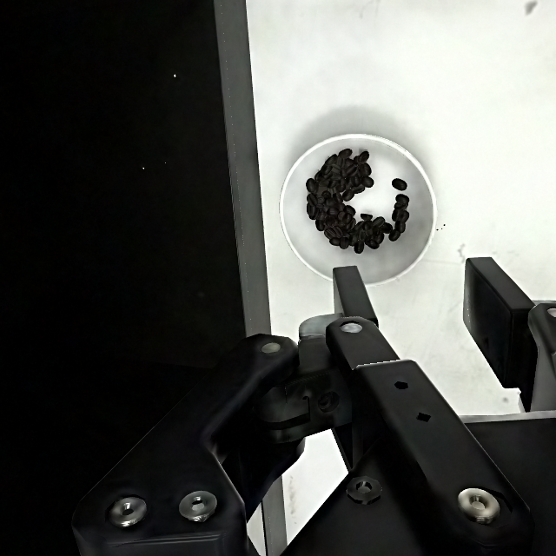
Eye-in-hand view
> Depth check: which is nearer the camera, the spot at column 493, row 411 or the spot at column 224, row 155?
The spot at column 224, row 155
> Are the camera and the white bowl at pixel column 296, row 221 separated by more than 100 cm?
No
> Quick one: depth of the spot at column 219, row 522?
7.6 cm
